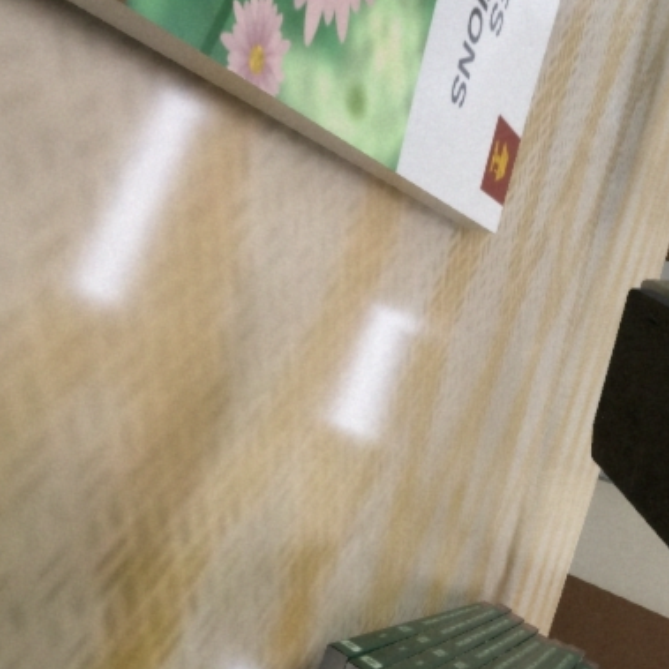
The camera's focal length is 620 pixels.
The surface at x=657, y=138 vs the surface at x=163, y=352: is the first one farther from the camera? Answer: yes
How far into the scene is the surface at x=159, y=546, counting from the camera? Answer: 16.5 cm
How far is the surface at x=246, y=406 from where the picture was taken? Answer: 18.3 cm
Check whether the distance from the camera to the surface at x=228, y=364 exceeds 30 cm. Answer: no
Which one's nearer, the surface at x=200, y=60 or the surface at x=631, y=362? Answer: the surface at x=631, y=362
dist the surface at x=631, y=362 to the surface at x=246, y=406? Answer: 12.3 cm
